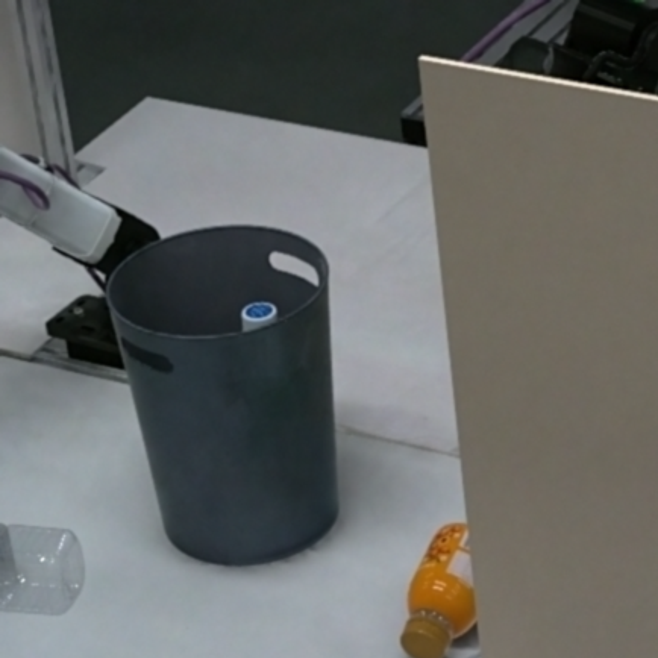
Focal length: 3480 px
length estimate for the dark grey bin at (194, 391):
0.3 meters.
the dark grey bin at (194, 391) observed depth:
2.9 meters.
